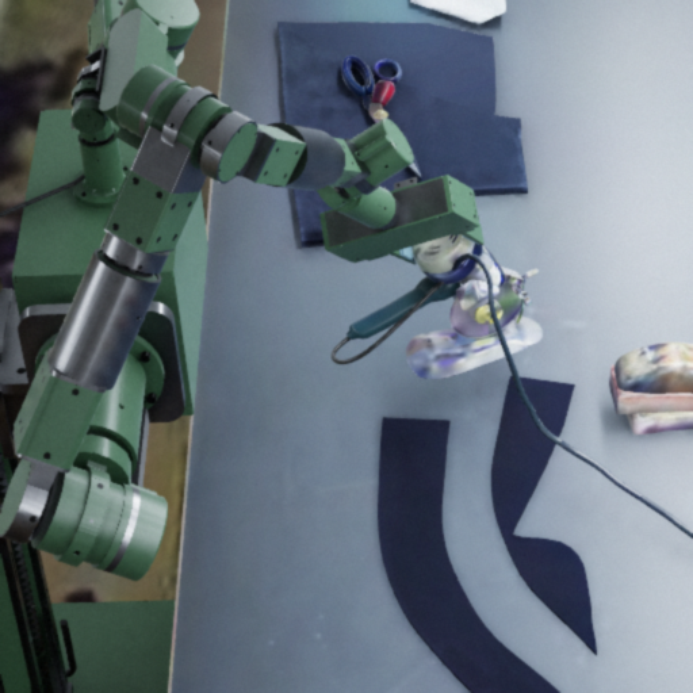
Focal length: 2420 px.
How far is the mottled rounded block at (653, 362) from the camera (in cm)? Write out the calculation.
True span ≈ 5.9 cm
Edges: (653, 343), (653, 393)
Span in the image = 393 − 343 = 50 px
Distance from the camera = focal length × true span ÷ span in the image = 2420 × 5.9 ÷ 50 = 285.6 cm
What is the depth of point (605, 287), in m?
3.009
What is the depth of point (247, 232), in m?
3.127
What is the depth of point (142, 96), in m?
2.140
